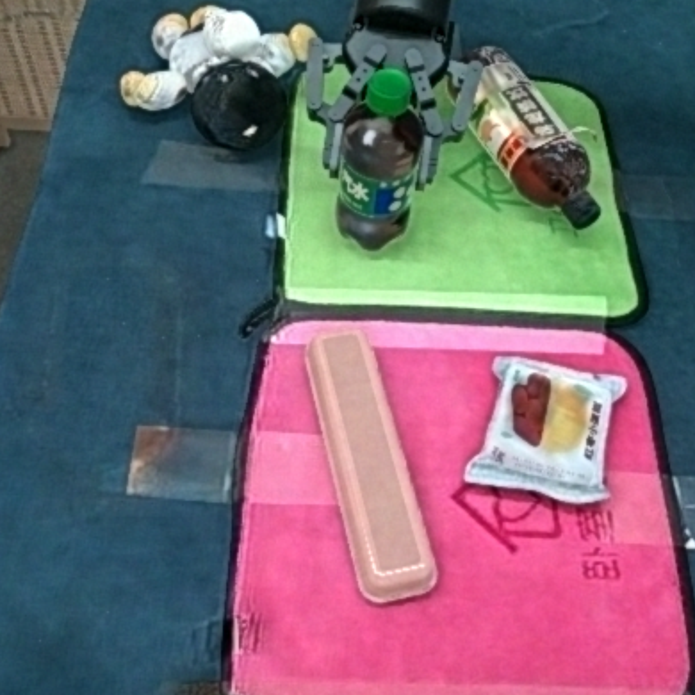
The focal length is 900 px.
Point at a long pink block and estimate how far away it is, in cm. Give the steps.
Location: (350, 359)
Edge pixels: (336, 329), (402, 593)
Size in the image = √((402 − 336)² + (593 − 329)²) = 272 px
Physical size ≈ 19.0 cm
Distance = focal length × physical size ÷ size in the image = 900 × 19.0 ÷ 272 = 62.9 cm
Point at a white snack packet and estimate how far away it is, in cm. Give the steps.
Location: (539, 428)
Edge pixels: (492, 420), (605, 441)
Size in the image = √((605 − 492)² + (441 − 420)²) = 115 px
Physical size ≈ 8.0 cm
Distance = focal length × physical size ÷ size in the image = 900 × 8.0 ÷ 115 = 62.6 cm
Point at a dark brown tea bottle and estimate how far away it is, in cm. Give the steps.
Location: (514, 102)
Edge pixels: (487, 151), (550, 105)
Size in the image = √((550 − 487)² + (151 − 105)²) = 78 px
Physical size ≈ 6.5 cm
Distance = focal length × physical size ÷ size in the image = 900 × 6.5 ÷ 78 = 75.0 cm
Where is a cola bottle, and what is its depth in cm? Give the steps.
Location: (366, 191)
Edge pixels: (342, 172), (413, 181)
Size in the image = √((413 − 342)² + (181 − 172)²) = 72 px
Physical size ≈ 5.4 cm
Distance = focal length × physical size ÷ size in the image = 900 × 5.4 ÷ 72 = 67.5 cm
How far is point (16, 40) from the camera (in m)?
1.555
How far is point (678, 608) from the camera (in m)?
0.576
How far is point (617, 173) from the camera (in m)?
0.805
